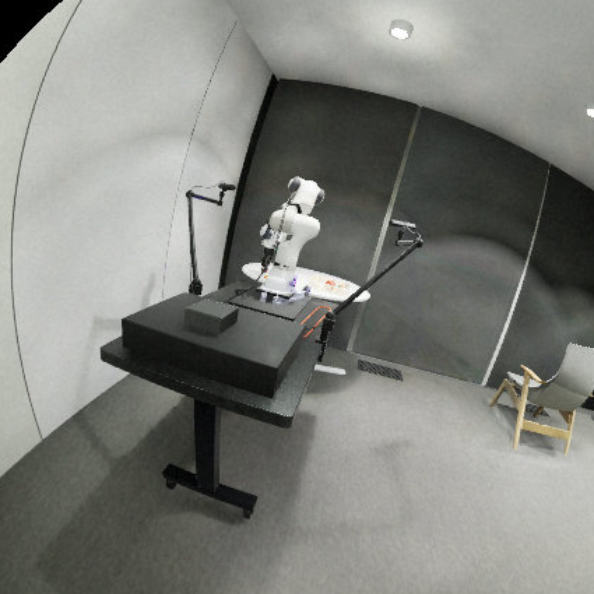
* **distance from camera to the spot at (355, 262):** 291 cm
* **the spot at (197, 41) observed depth:** 145 cm
* **distance camera to the spot at (222, 168):** 249 cm
* **camera proximity the spot at (378, 234) vs the spot at (397, 418):** the spot at (397, 418)
